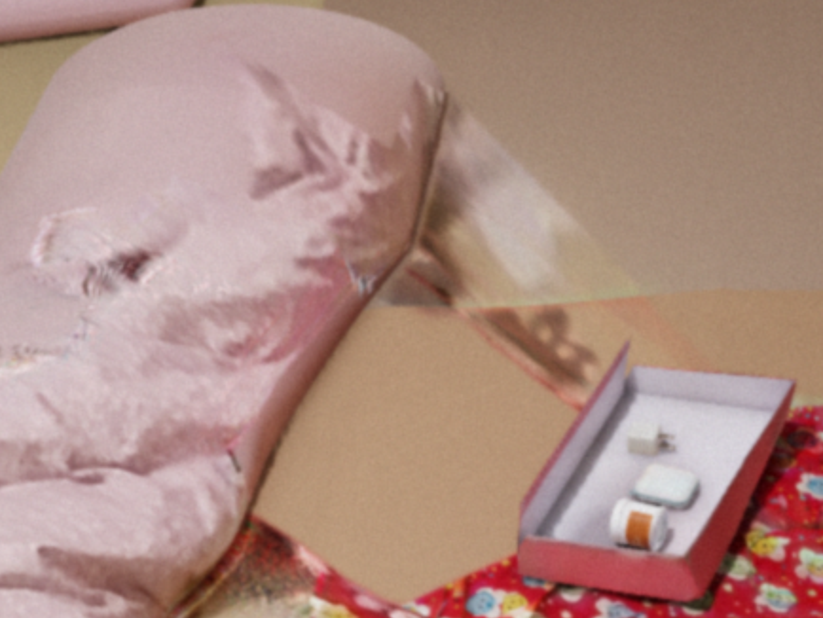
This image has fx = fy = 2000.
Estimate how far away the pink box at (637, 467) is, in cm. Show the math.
Actual span: about 18.3 cm
Edges: (565, 435), (743, 515)
Span in pixels = sqrt((743 - 565)^2 + (515 - 435)^2) = 195 px
Distance = focal length * actual span / span in pixels = 2000 * 18.3 / 195 = 187.7 cm
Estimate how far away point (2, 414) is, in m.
1.994
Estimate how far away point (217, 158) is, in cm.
231.1
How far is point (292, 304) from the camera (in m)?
2.202
